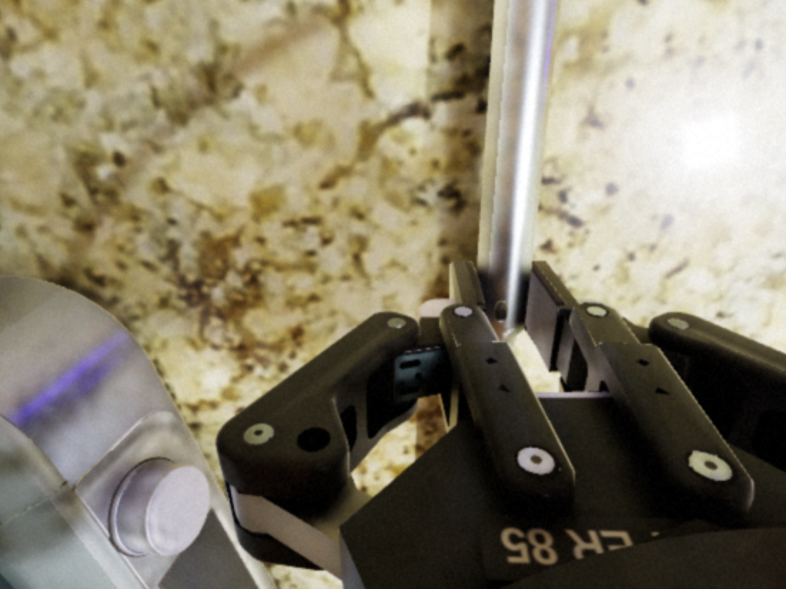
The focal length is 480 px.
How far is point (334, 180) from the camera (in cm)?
17.3
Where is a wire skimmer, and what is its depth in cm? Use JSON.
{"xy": [518, 161], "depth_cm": 13.6}
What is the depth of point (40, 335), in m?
0.160
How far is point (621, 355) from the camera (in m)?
0.098
